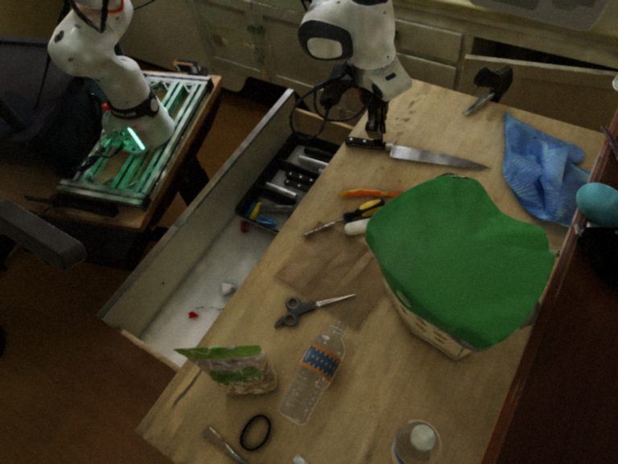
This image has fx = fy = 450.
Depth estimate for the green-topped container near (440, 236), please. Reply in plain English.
The green-topped container near (440, 236) appears at a camera distance of 69.0cm.

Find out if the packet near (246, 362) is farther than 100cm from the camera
Nope.

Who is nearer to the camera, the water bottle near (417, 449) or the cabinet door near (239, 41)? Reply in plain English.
In the depth comparison of the water bottle near (417, 449) and the cabinet door near (239, 41), the closer one is the water bottle.

